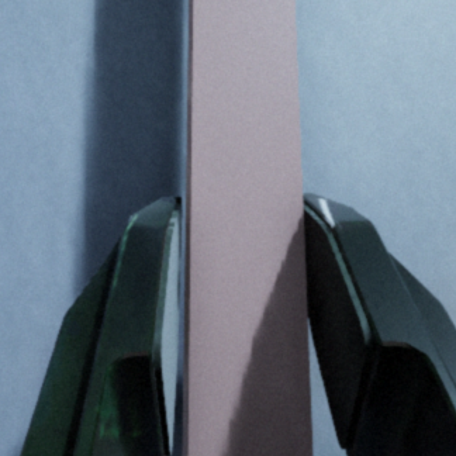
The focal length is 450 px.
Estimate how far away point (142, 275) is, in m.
0.068
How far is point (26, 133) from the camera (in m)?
0.152
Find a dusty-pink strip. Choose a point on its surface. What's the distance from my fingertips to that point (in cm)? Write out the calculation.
Where the fingertips would meet: pixel (239, 207), depth ≈ 11.0 cm
Dusty-pink strip: pixel (244, 341), depth ≈ 8.8 cm
Forward = object depth − fingertip depth = 8.8 − 11.0 = -2.2 cm
Right of the fingertips ≈ 0.0 cm
Down from the fingertips ≈ 2.4 cm
Straight-line distance = √(forward² + right² + down²) = √((-2.2)² + 0.0² + 2.4²) = 3.3 cm
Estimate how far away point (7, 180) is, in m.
0.148
